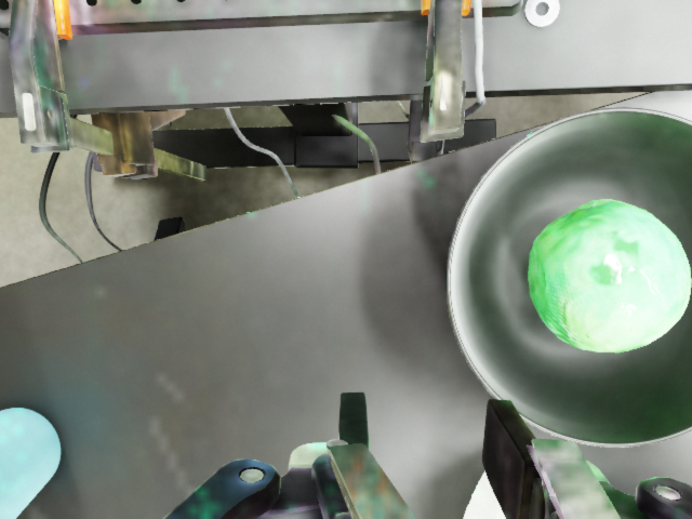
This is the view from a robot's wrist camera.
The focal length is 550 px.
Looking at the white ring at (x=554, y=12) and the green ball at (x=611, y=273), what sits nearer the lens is the green ball.
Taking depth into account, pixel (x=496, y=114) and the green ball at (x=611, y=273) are 86 cm apart.
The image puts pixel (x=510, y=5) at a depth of 30 cm.
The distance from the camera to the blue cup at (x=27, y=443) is 33 cm.
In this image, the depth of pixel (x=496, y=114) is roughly 105 cm.
